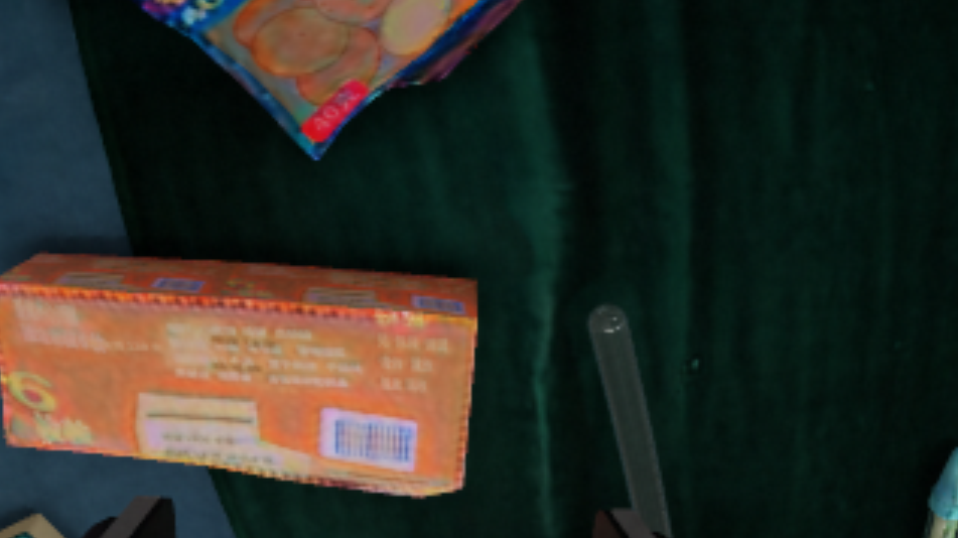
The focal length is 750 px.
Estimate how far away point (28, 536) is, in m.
0.385
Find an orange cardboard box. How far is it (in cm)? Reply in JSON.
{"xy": [216, 337], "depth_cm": 31.1}
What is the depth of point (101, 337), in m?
0.310
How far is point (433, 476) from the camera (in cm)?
33.9
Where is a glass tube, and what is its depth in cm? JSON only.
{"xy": [614, 324], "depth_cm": 33.5}
